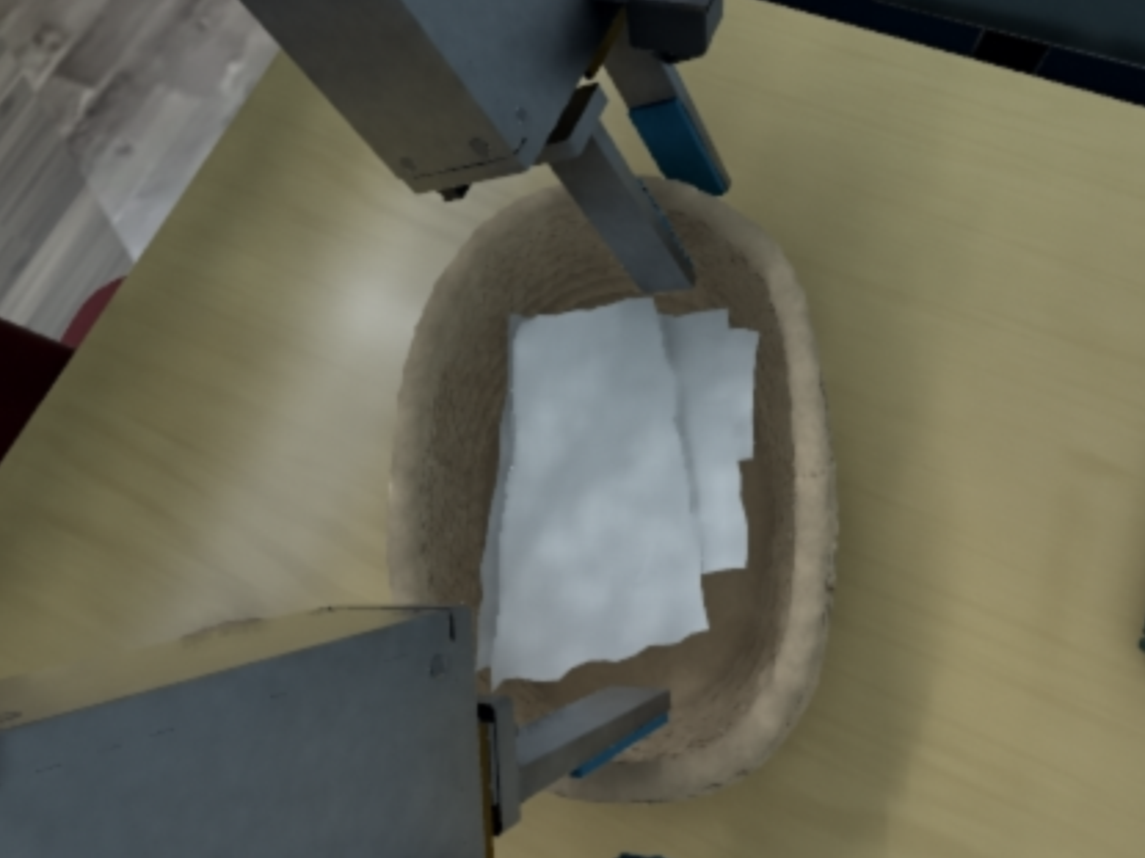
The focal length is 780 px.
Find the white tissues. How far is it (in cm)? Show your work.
Location: (633, 417)
Opposite edges: (608, 658), (628, 298)
Size in pixels = √((628 − 608)² + (658 − 298)²) = 361 px
Real size ≈ 12.7 cm
Distance = focal length × real size / size in pixels = 780 × 12.7 / 361 = 27.4 cm
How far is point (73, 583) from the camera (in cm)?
34.3
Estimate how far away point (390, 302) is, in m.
0.376
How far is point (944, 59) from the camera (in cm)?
39.6
